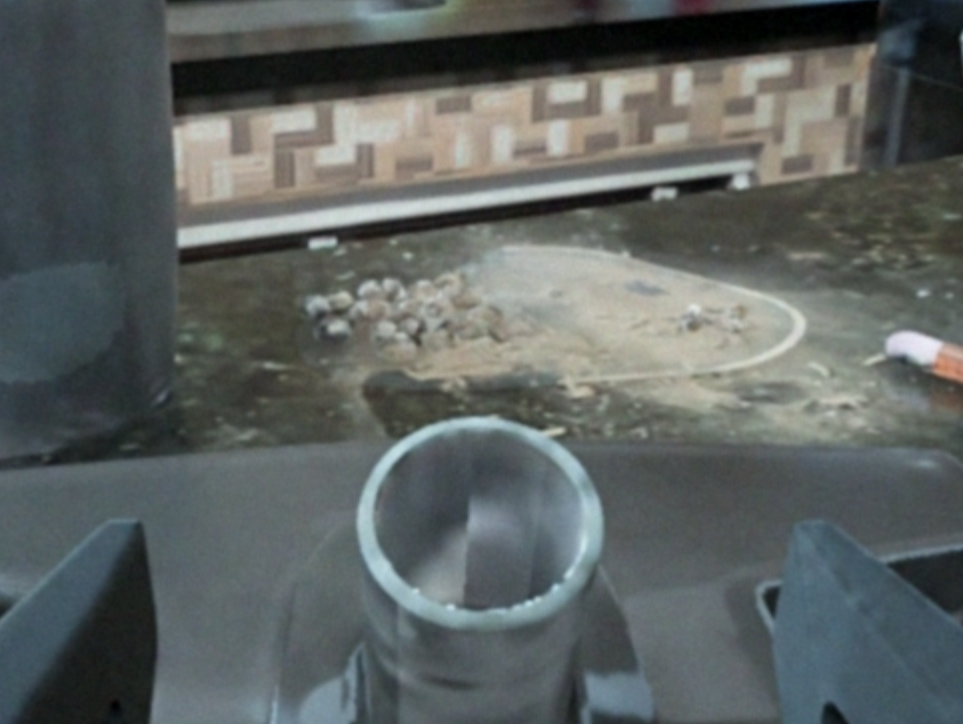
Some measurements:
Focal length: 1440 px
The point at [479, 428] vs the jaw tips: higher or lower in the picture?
higher
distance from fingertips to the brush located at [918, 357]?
0.309 meters
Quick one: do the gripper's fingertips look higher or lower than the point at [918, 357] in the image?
lower
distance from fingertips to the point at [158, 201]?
0.274 meters
